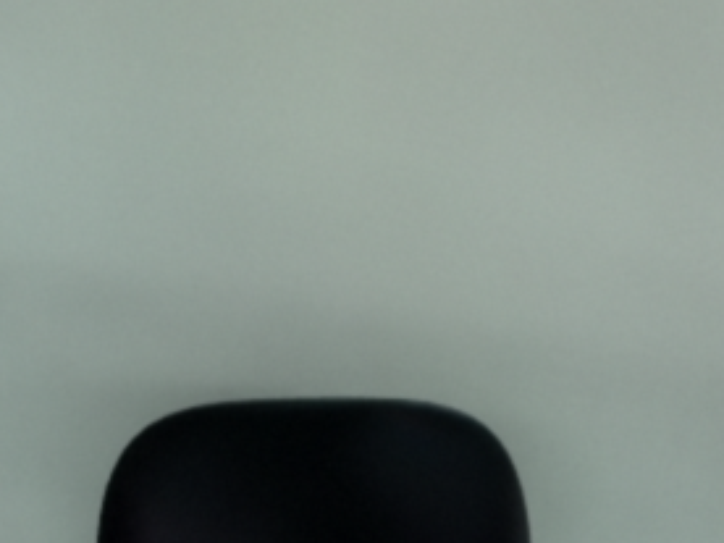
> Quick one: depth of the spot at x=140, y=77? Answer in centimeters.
approx. 12 cm
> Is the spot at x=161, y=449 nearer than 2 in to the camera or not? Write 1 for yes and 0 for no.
0
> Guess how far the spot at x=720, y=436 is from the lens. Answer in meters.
approx. 0.14 m
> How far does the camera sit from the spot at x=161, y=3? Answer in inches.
approx. 5 in
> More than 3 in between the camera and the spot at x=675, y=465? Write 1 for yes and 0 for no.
1
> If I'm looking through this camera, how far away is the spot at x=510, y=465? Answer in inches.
approx. 3 in
